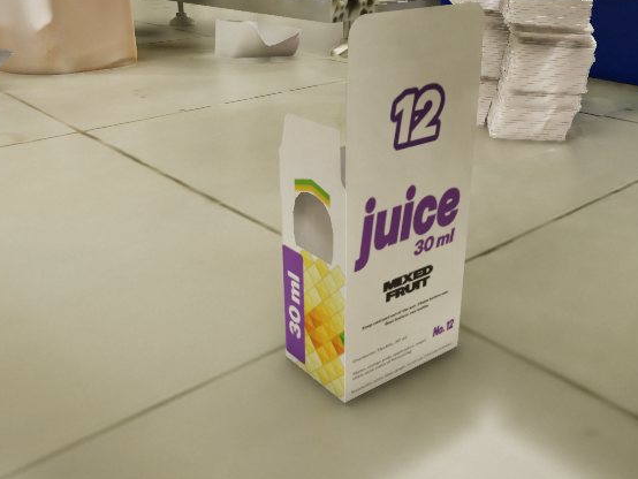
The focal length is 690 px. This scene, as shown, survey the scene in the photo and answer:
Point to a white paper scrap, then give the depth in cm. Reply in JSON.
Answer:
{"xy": [249, 42], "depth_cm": 92.0}

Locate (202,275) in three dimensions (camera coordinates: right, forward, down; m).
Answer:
(-0.064, 0.378, 0.020)

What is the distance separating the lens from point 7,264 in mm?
392

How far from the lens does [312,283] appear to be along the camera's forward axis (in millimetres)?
272

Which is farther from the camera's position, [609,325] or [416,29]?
[609,325]

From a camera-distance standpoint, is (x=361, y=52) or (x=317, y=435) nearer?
(x=361, y=52)

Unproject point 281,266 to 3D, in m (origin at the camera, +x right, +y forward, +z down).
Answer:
(-0.021, 0.387, 0.015)

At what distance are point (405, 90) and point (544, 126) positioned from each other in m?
0.391

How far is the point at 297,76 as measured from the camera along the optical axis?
0.841 meters

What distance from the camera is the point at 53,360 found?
0.307 metres

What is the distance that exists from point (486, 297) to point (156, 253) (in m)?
0.188

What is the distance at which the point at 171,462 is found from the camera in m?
0.249

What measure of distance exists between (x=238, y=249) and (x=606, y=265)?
0.683 ft

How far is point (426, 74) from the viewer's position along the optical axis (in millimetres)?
243

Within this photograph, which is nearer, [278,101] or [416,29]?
[416,29]

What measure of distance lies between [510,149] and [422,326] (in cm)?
32.7

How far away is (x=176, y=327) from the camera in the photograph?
13.01 inches

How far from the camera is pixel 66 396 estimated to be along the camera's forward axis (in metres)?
0.284
